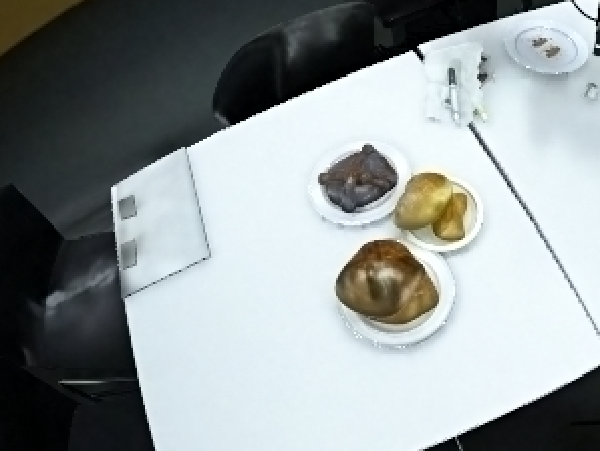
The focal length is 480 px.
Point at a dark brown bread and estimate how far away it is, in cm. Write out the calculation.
Pixel: (377, 174)
Edge pixels: (328, 199), (388, 161)
Apparent span = √((388 - 328)² + (199 - 161)²) = 71 px
True span ≈ 12.6 cm
Distance from the camera = focal length × true span / apparent span = 480 × 12.6 / 71 = 85.2 cm
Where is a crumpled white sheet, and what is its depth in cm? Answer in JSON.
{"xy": [441, 63], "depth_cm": 95.6}
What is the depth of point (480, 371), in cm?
68.7
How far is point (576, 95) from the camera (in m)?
0.88
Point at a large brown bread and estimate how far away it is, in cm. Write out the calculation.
Pixel: (375, 262)
Edge pixels: (352, 311), (408, 248)
Apparent span = √((408 - 352)² + (311 - 248)²) = 84 px
True span ≈ 12.6 cm
Distance from the camera = focal length × true span / apparent span = 480 × 12.6 / 84 = 72.0 cm
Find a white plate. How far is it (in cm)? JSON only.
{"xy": [546, 27], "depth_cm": 97.2}
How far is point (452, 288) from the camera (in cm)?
74.0
